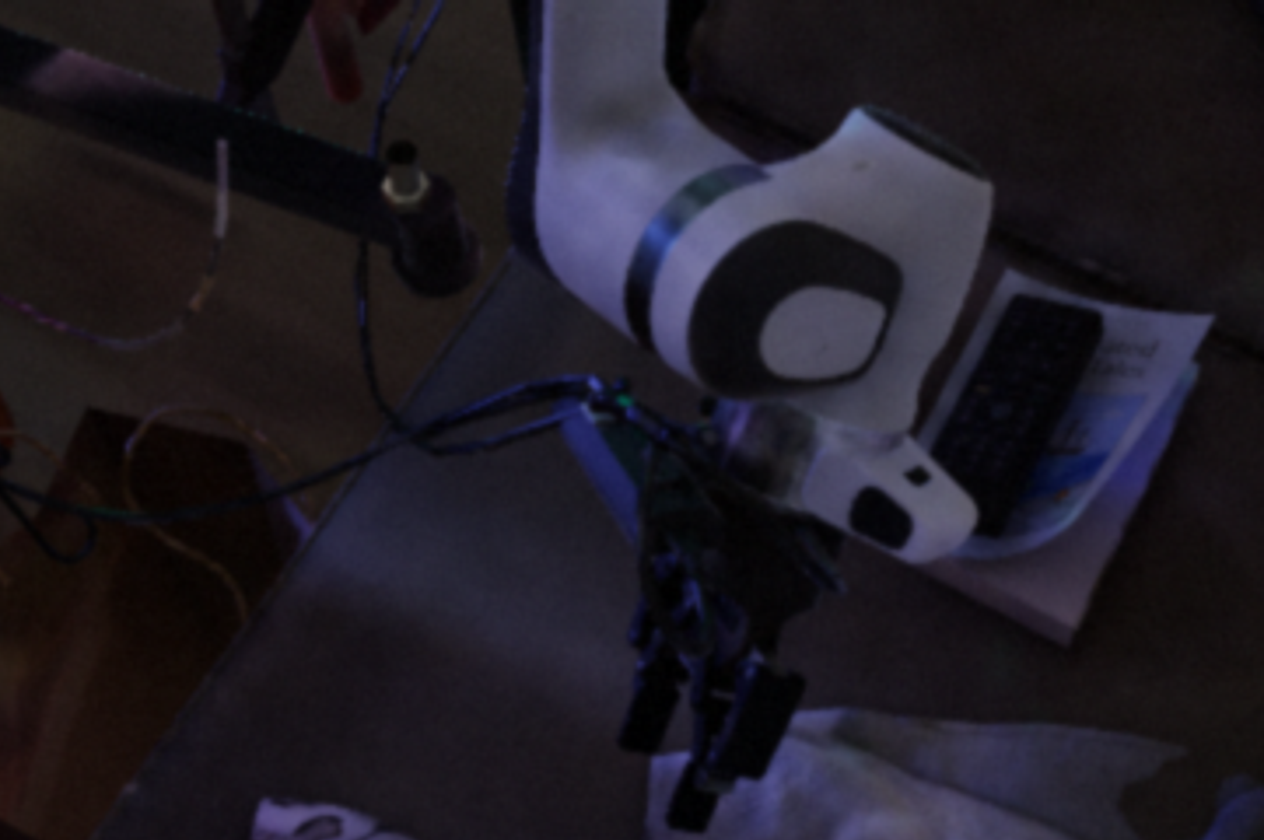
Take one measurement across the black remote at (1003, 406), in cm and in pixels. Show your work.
Physical span ≈ 5.9 cm
Opposite edges: (963, 385), (1053, 432)
Span in the image = √((1053 − 963)² + (432 − 385)²) = 102 px
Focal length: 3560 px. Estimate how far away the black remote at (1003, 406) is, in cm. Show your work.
Distance = focal length × physical span / span in the image = 3560 × 5.9 / 102 = 205.9 cm
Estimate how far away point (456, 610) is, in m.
1.971
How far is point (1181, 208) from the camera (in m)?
2.062
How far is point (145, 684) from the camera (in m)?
2.388
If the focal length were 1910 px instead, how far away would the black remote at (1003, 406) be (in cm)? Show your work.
Distance = focal length × physical span / span in the image = 1910 × 5.9 / 102 = 110.5 cm
